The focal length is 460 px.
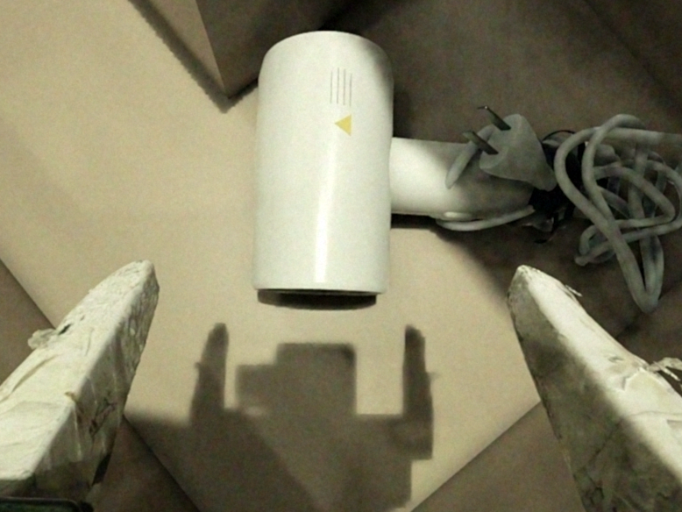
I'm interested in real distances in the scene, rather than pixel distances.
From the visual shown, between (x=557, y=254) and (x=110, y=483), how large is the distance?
10.78 inches

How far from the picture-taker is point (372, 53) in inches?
8.94

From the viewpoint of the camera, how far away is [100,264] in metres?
0.27

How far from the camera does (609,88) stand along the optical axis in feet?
1.01

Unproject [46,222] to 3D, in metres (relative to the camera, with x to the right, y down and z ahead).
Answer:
(-0.177, -0.020, 0.265)

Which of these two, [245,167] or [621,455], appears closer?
[621,455]

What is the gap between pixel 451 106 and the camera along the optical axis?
29.6cm

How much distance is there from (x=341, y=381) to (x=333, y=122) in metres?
0.15

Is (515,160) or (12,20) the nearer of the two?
(515,160)

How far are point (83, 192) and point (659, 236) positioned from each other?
34.9 centimetres

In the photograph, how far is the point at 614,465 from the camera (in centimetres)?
8.7

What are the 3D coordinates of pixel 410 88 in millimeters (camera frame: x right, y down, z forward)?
(41, -102, 295)

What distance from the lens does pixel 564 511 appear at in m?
0.19

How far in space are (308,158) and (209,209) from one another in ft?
0.30

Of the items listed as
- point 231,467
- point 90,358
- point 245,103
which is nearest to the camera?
point 90,358

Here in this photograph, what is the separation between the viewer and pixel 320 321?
0.896 ft

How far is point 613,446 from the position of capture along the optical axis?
8.7 centimetres
